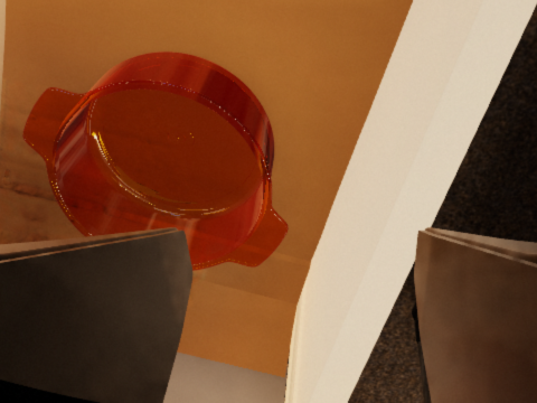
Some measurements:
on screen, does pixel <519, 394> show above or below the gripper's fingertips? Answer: below
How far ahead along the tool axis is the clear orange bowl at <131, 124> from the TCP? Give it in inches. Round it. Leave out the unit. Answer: 6
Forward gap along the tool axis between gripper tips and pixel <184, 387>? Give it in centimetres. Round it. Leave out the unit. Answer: 8
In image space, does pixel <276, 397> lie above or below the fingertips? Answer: below
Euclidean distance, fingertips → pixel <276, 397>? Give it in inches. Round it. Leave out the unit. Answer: 8
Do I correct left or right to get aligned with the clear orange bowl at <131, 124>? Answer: left
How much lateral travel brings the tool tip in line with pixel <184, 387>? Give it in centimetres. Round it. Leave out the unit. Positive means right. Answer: -6
